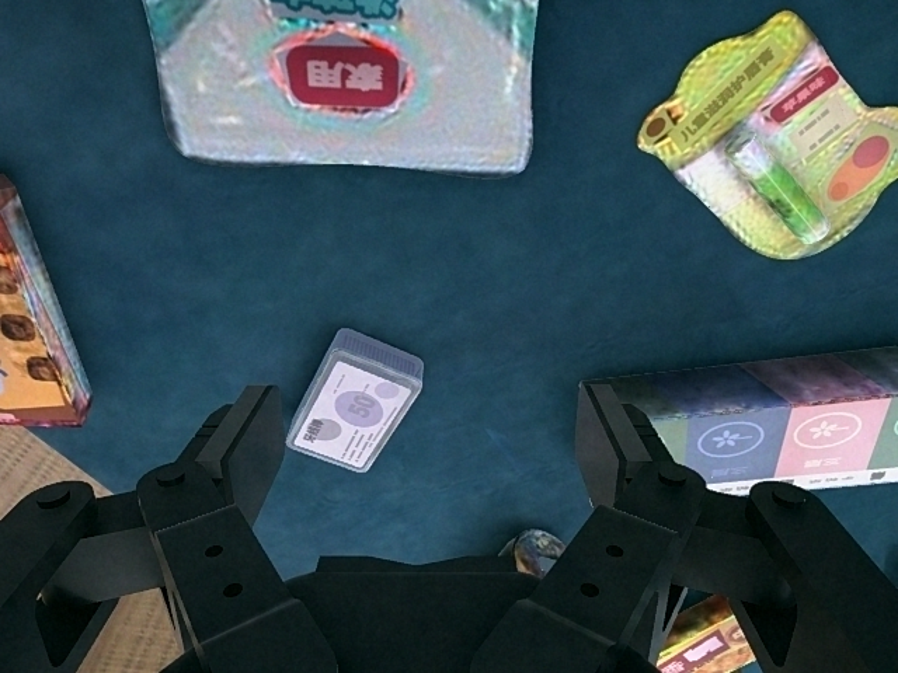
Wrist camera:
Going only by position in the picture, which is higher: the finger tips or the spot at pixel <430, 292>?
The spot at pixel <430, 292>.

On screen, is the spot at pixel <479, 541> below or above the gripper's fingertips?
Below.

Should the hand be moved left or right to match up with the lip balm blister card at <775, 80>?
Right.

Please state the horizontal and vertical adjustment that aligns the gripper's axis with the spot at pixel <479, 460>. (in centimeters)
Right 3 cm / down 17 cm.

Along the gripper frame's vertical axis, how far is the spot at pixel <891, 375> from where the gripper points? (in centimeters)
Down 7 cm.

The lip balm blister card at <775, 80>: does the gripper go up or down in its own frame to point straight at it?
Up.

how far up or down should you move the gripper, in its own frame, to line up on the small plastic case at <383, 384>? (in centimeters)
Down 8 cm.

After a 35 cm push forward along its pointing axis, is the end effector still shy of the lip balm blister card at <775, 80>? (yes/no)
No.

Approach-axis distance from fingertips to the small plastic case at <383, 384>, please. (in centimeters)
About 18 cm.

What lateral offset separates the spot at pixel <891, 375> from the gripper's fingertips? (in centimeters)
Right 26 cm.

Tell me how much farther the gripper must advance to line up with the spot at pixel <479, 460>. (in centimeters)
About 23 cm.

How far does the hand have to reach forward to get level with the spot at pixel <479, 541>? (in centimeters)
About 25 cm.

